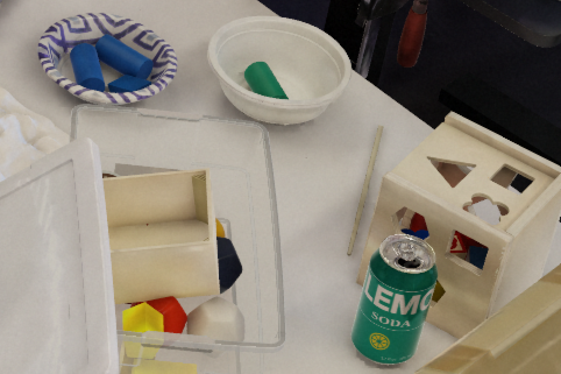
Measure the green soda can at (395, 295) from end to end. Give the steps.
Physical span ≈ 12.8 cm
Edge pixels: (378, 363), (412, 235)
Span in the image = √((412 - 378)² + (363 - 235)²) = 132 px
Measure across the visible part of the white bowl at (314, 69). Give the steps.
Physical span ≈ 15.2 cm
Edge pixels: (213, 71), (351, 71)
Span in the image = 351 - 213 = 138 px
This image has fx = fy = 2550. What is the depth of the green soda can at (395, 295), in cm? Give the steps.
Depth = focal length × physical span / span in the image = 2550 × 12.8 / 132 = 247.3 cm
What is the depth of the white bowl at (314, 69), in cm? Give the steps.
Depth = focal length × physical span / span in the image = 2550 × 15.2 / 138 = 280.9 cm
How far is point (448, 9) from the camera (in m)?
4.297
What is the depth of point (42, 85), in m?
2.714
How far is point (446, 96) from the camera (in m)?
3.979
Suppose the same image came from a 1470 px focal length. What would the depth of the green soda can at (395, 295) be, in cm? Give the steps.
Depth = focal length × physical span / span in the image = 1470 × 12.8 / 132 = 142.5 cm
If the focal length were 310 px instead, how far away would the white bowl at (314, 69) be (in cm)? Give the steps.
Depth = focal length × physical span / span in the image = 310 × 15.2 / 138 = 34.1 cm
